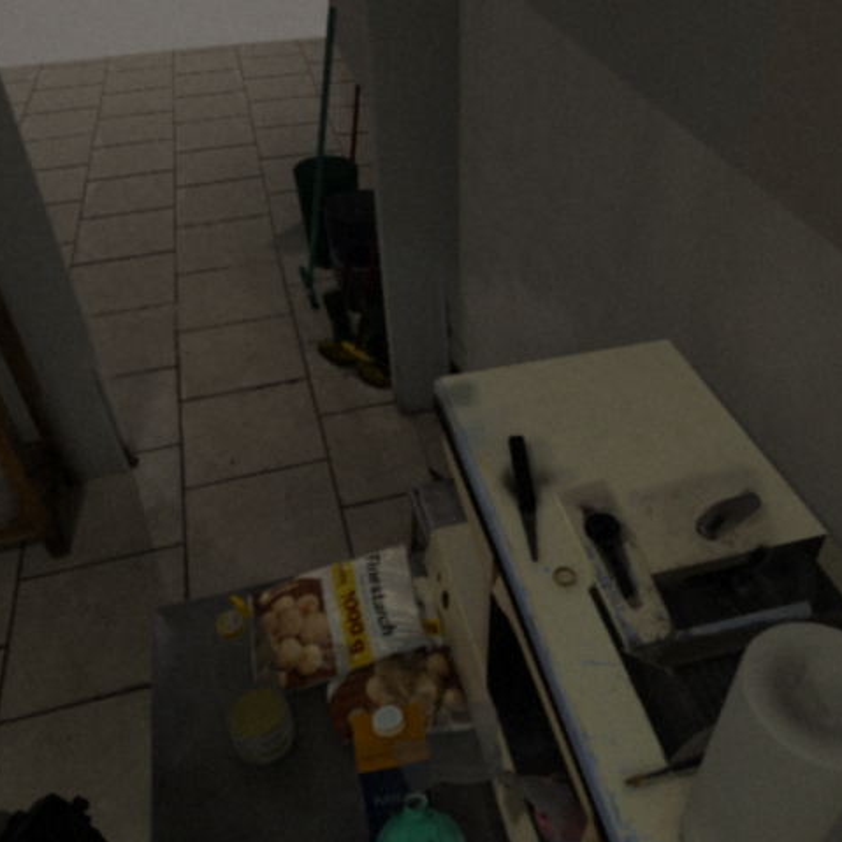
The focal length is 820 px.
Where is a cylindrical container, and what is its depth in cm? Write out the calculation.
Pixel: (257, 737)
Edge pixels: (214, 688), (279, 672)
Size in the image = √((279 - 214)² + (688 - 672)²) = 67 px
Physical size ≈ 7.4 cm
Depth = focal length · physical size / size in the image = 820 · 7.4 / 67 = 90.6 cm
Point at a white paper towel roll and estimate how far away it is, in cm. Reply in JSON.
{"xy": [800, 769], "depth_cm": 46.2}
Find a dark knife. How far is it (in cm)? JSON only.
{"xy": [524, 507], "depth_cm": 87.0}
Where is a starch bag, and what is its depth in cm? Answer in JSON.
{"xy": [315, 623], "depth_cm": 114.2}
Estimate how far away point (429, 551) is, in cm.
125.3
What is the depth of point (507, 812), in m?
0.973
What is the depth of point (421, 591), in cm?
121.9
